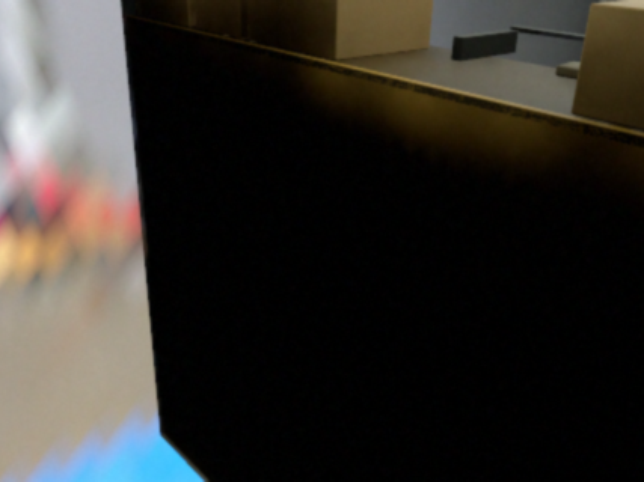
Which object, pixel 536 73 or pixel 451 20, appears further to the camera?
pixel 451 20

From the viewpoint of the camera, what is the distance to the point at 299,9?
1.438 m

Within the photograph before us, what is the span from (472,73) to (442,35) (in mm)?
1690

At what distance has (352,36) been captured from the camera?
4.596ft

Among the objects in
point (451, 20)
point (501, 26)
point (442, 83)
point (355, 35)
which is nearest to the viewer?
point (442, 83)

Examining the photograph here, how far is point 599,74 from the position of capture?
0.983 metres

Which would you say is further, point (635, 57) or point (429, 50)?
point (429, 50)

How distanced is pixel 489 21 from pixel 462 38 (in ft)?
5.961

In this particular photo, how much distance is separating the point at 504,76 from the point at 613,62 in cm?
34.5

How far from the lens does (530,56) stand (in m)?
3.379

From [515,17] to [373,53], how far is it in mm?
2015

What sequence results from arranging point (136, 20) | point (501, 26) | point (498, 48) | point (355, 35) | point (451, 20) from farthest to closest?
1. point (501, 26)
2. point (451, 20)
3. point (136, 20)
4. point (498, 48)
5. point (355, 35)

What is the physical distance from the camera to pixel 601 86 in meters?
0.986

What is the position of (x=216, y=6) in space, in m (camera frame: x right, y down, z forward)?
(-0.257, -0.571, 1.664)

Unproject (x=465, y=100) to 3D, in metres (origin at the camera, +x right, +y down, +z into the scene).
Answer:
(0.240, -0.236, 1.142)

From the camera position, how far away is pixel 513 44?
60.65 inches

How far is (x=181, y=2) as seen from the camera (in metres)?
1.777

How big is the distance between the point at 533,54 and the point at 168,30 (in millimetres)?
2179

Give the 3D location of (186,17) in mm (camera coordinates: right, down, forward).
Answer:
(-353, -583, 1779)

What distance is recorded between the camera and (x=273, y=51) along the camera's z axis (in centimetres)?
149.8

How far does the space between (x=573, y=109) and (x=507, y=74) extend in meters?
0.310

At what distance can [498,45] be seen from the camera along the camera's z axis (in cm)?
150.4

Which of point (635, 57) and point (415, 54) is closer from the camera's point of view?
point (635, 57)
